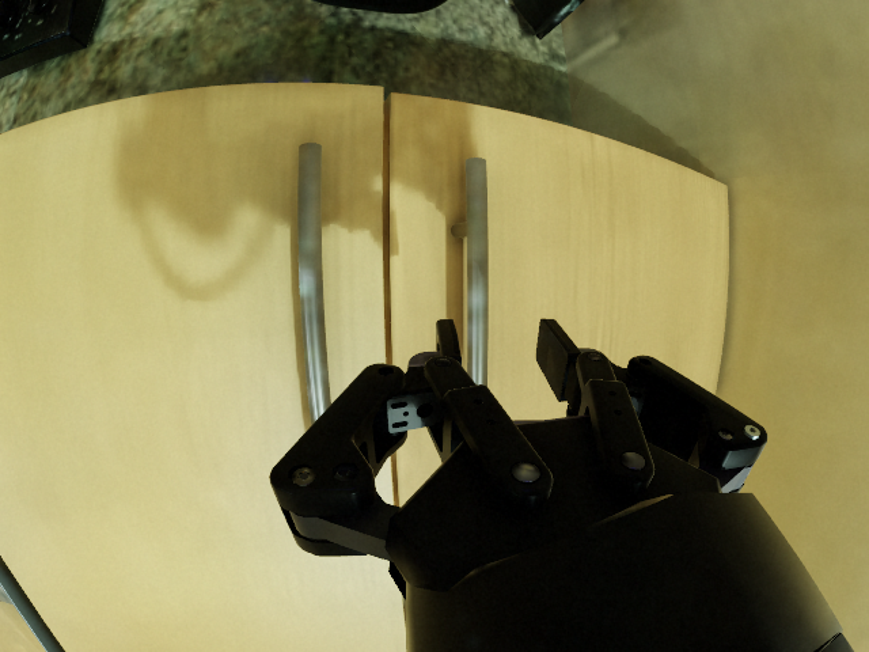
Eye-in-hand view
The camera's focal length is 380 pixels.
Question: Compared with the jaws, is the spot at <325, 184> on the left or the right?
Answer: Left

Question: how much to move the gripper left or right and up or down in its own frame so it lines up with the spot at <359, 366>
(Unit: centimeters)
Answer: Left by 7.1 centimeters; down by 3.7 centimeters

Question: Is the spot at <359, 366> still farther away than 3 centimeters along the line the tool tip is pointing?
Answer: Yes

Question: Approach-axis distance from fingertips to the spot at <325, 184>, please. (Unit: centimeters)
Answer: 6.0 centimeters

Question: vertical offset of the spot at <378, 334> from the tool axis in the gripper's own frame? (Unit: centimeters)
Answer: Down by 2.0 centimeters

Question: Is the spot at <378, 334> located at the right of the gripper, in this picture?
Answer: No

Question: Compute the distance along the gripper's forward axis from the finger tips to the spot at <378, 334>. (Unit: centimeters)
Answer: 4.9 centimeters

